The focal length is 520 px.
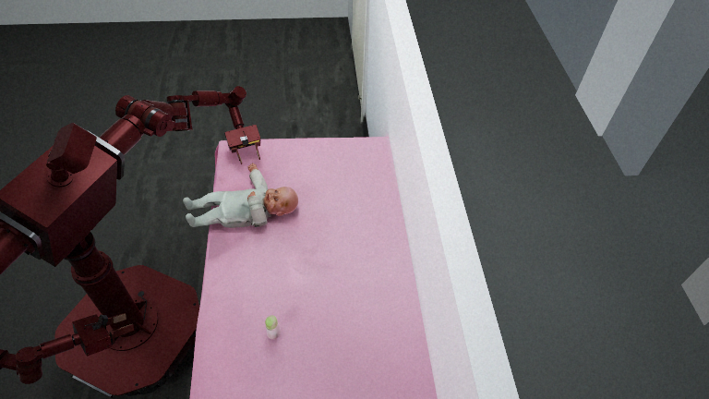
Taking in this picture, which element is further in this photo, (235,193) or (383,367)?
(235,193)

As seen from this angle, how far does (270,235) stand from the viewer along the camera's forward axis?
2.096 metres

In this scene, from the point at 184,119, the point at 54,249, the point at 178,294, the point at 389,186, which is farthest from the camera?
the point at 178,294

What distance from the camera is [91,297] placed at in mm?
2042

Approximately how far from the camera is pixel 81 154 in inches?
53.51

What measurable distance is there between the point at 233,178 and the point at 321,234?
49.4 cm

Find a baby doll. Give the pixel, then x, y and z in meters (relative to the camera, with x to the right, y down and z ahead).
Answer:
(248, 214), at (-0.421, 0.061, 2.079)

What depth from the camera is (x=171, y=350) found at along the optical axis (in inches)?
89.64

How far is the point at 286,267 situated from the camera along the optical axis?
6.565 feet

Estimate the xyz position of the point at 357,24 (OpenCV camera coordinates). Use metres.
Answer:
(0.023, -1.225, 3.654)

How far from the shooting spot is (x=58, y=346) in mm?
1576

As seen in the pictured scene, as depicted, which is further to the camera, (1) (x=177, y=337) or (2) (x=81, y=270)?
(1) (x=177, y=337)

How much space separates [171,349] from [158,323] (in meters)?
0.148

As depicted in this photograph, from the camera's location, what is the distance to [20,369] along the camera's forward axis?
1.534m

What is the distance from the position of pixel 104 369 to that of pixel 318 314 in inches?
40.72

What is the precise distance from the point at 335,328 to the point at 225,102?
3.623 ft

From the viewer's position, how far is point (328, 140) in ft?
8.046

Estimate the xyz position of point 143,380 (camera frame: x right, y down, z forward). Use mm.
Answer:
(-886, 758, 2191)
